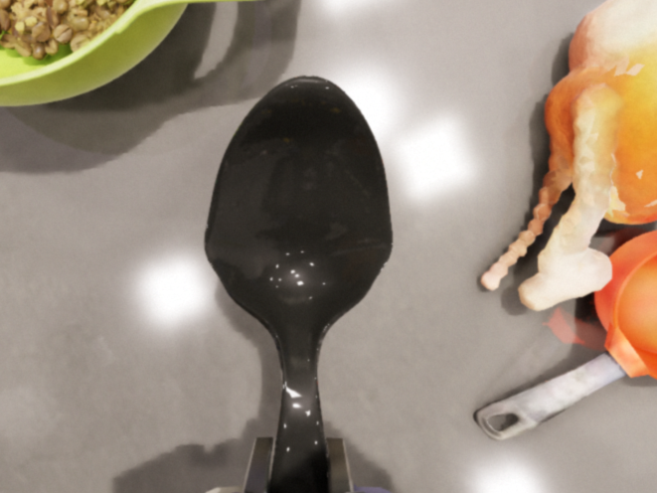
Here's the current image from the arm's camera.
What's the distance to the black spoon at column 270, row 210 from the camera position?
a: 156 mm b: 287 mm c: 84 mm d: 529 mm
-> a
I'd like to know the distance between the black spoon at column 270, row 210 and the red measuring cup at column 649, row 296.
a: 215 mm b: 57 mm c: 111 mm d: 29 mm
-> a
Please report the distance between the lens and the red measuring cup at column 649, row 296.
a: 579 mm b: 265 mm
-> b
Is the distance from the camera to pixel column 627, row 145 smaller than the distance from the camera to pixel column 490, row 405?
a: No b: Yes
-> b
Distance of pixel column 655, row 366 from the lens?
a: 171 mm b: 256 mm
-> b
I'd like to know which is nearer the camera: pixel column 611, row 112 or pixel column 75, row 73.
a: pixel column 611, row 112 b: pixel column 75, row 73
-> b
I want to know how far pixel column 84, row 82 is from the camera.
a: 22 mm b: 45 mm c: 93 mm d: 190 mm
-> d
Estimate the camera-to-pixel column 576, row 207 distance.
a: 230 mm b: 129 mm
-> a
